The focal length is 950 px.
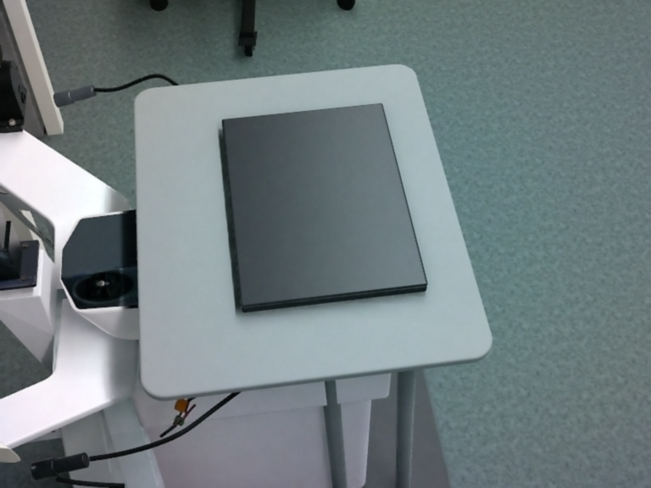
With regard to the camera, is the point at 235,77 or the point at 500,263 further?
the point at 235,77

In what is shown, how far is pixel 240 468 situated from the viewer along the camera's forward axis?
1531 millimetres

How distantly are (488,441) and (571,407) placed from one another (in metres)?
0.199

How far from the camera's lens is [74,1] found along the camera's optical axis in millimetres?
2812

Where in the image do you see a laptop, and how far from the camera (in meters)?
[308,207], 1.234 meters

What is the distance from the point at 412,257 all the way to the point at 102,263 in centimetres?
41.9

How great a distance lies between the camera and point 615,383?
202.0cm

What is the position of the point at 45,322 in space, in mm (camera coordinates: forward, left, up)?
(1288, 381, -106)

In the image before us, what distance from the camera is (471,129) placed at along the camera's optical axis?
8.147ft

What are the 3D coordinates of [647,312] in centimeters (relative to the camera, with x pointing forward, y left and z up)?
(213.1, -72.3, -15.3)

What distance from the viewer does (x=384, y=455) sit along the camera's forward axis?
171.5 centimetres

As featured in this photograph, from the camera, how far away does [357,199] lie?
48.87 inches

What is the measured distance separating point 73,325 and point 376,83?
21.94 inches

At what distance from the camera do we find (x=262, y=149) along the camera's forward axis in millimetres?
1297

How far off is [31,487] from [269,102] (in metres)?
0.989

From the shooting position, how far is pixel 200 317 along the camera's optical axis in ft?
3.783

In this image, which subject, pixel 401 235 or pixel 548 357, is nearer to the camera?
pixel 401 235

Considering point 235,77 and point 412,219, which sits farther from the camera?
point 235,77
